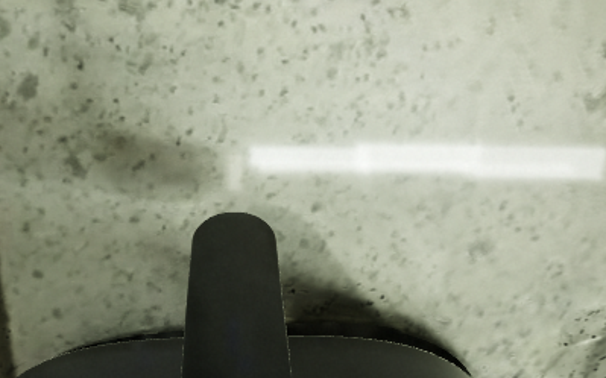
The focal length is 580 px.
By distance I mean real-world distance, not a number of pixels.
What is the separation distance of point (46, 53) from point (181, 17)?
58mm

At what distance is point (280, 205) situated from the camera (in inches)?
10.55

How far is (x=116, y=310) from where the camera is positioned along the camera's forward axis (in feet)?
0.93

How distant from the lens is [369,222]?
0.28 m

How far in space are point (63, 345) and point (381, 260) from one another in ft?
0.54

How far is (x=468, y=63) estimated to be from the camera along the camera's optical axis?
0.819ft

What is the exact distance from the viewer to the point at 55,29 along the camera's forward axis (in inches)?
8.75

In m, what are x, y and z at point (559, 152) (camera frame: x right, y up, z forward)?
(0.113, 0.017, 0.273)

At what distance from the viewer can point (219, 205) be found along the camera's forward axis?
26.5cm

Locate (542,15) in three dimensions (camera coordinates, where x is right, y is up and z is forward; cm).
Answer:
(9.7, 7.1, 24.5)

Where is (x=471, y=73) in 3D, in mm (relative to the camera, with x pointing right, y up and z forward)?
(70, 49, 252)

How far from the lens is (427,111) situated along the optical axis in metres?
0.26

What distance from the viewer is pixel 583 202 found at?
285mm

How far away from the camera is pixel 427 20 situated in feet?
0.79

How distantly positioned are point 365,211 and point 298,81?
7.0 cm
